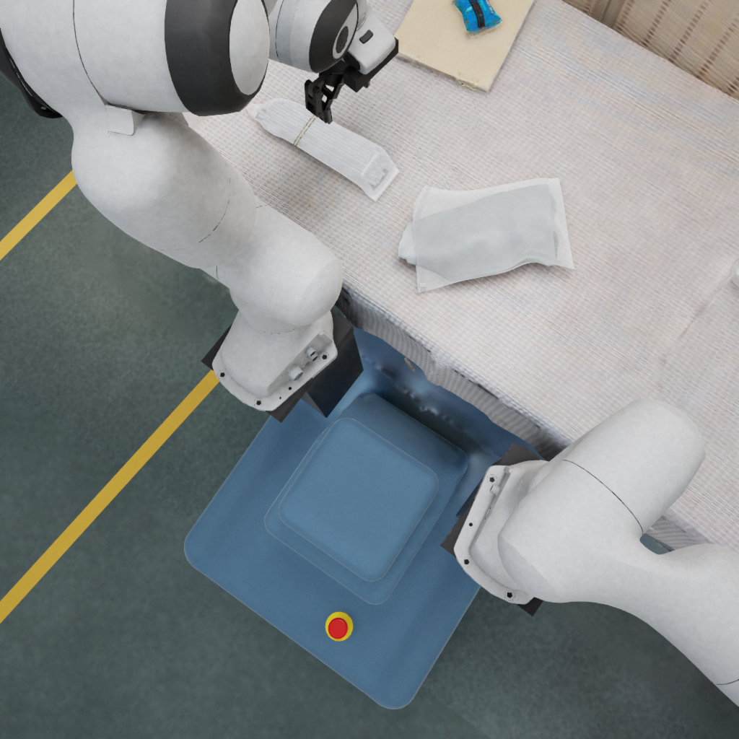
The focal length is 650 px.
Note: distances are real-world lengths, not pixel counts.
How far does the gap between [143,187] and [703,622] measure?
2.058ft

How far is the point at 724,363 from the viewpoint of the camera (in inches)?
42.31

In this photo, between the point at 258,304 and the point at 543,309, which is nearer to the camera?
the point at 258,304

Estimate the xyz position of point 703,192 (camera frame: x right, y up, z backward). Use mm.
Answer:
(594, 314, -1145)

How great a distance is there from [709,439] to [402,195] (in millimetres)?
665

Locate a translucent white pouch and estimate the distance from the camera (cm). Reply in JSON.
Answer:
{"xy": [505, 216], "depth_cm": 106.2}

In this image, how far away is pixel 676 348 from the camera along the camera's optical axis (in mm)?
1085

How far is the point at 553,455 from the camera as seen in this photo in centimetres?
115.4

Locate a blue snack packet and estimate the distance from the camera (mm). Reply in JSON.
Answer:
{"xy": [477, 21], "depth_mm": 1215}

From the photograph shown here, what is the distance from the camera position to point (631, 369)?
108.0 centimetres

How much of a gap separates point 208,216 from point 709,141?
1006 mm

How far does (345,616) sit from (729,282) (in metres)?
1.000

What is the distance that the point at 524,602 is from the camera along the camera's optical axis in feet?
3.215

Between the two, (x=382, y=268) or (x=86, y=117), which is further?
(x=382, y=268)

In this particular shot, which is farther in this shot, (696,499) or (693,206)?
(693,206)

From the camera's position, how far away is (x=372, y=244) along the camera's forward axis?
1.156m

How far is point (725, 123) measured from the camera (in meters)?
1.173

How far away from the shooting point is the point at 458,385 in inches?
46.75

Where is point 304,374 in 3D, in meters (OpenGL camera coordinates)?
(-0.108, -0.008, -1.078)
